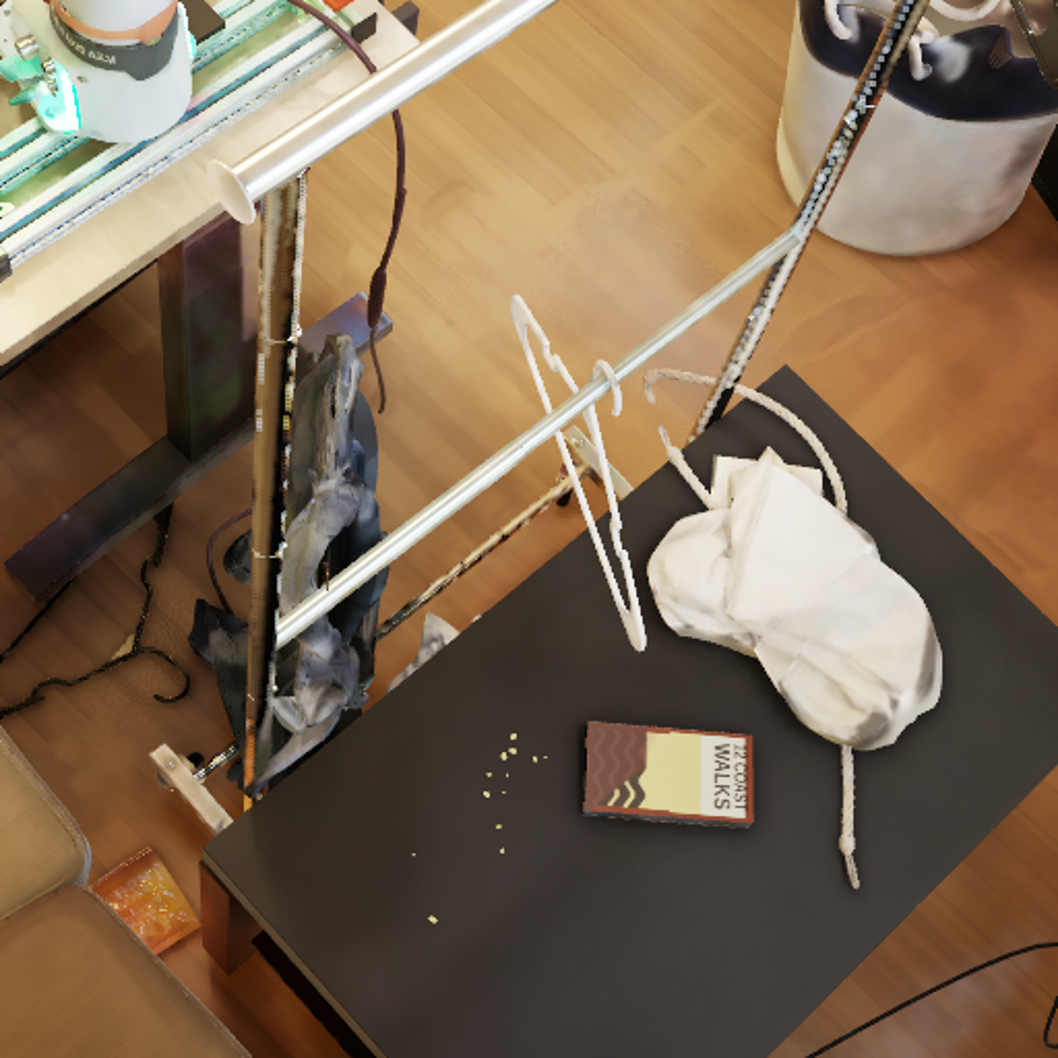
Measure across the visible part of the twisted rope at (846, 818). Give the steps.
True size ≈ 15.2 cm
Edge pixels: (843, 744), (850, 880)
Size in pixels = √((850 - 843)² + (880 - 744)²) = 136 px
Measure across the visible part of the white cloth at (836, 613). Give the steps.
True size ≈ 33.5 cm
Edge pixels: (697, 514), (940, 688)
Size in pixels = √((940 - 697)² + (688 - 514)²) = 299 px
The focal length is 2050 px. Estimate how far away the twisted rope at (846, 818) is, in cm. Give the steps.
Depth = focal length × true size / size in pixels = 2050 × 15.2 / 136 = 229.1 cm
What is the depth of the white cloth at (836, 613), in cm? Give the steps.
Depth = focal length × true size / size in pixels = 2050 × 33.5 / 299 = 229.7 cm
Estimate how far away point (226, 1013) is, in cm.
252.7
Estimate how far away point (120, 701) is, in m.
2.668
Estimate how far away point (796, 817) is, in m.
2.249
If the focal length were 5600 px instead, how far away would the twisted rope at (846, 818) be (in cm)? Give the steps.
Depth = focal length × true size / size in pixels = 5600 × 15.2 / 136 = 625.9 cm
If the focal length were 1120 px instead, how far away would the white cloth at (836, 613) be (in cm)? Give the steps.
Depth = focal length × true size / size in pixels = 1120 × 33.5 / 299 = 125.5 cm
